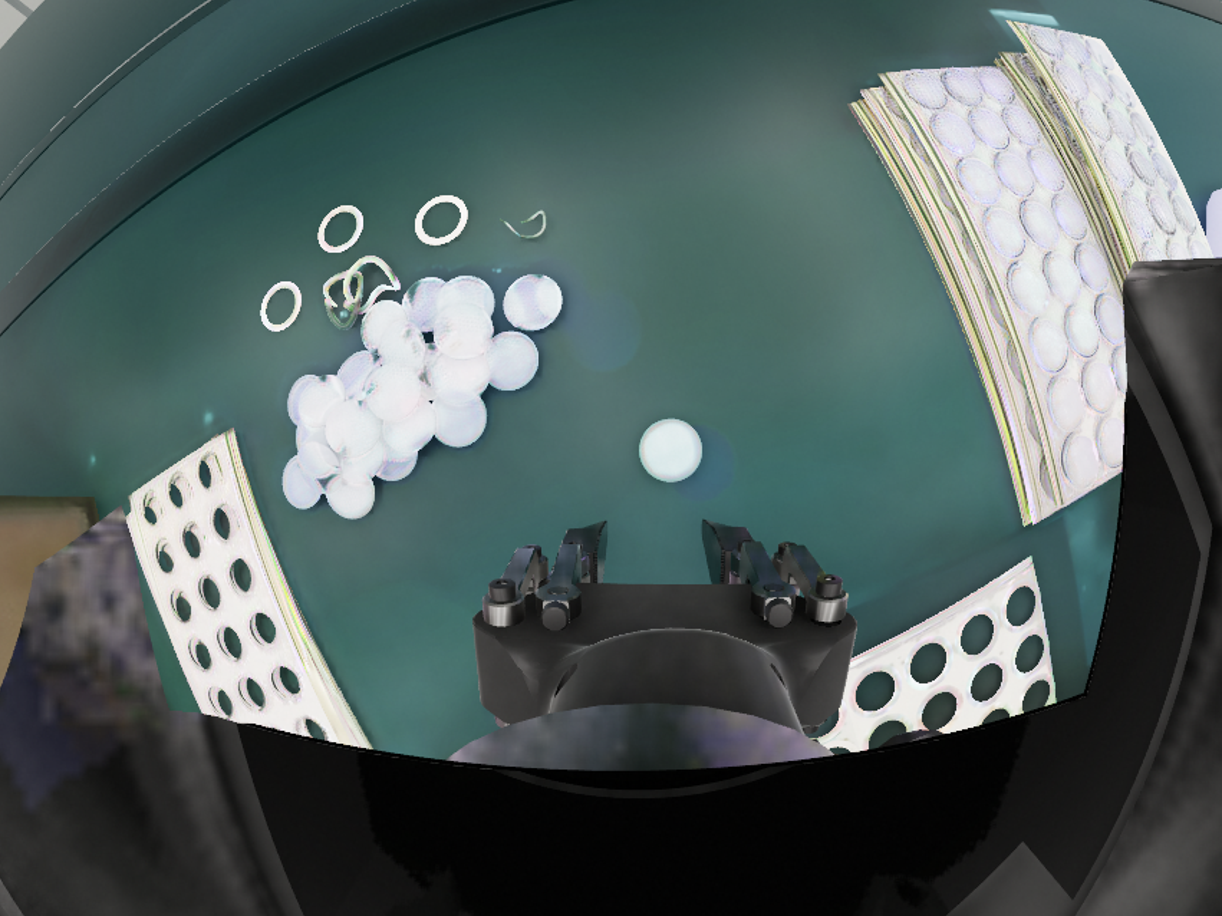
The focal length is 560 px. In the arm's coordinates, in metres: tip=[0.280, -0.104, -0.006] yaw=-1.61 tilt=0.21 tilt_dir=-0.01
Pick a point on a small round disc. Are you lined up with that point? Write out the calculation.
Small round disc: at (671, 445)
Where the gripper would land: (653, 520)
Error right in the image ~ 0.009 m
Error up in the image ~ 0.037 m
Image right, in the arm's axes = (cos(yaw), sin(yaw)) = (cos(-1.61), sin(-1.61)) = (-0.039, -0.999)
Image up, in the arm's axes = (-sin(yaw), cos(yaw)) = (0.999, -0.039)
Move = error right * image right + error up * image up = 0.009 * (-0.039, -0.999) + 0.037 * (0.999, -0.039) = (0.037, -0.010) m
Target = tip + move = (0.280, -0.104) + (0.037, -0.010) = (0.317, -0.114) m
Length of the move = sqrt(0.037**2 + (-0.010)**2) = 0.038 m
Lined up (within 0.02 m)? 0.038 >= 0.02, so no
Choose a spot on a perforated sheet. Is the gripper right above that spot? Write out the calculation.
Perforated sheet: at (348, 722)
Where the gripper would land: (653, 520)
Error right in the image ~ -0.178 m
Error up in the image ~ -0.129 m
Image right, in the arm's axes = (cos(yaw), sin(yaw)) = (cos(-1.61), sin(-1.61)) = (-0.039, -0.999)
Image up, in the arm's axes = (-sin(yaw), cos(yaw)) = (0.999, -0.039)
Move = error right * image right + error up * image up = -0.178 * (-0.039, -0.999) + (-0.129) * (0.999, -0.039) = (-0.122, 0.183) m
Target = tip + move = (0.280, -0.104) + (-0.122, 0.183) = (0.158, 0.079) m
Length of the move = sqrt((-0.122)**2 + 0.183**2) = 0.220 m
Lined up (within 0.02 m)? 0.220 >= 0.02, so no
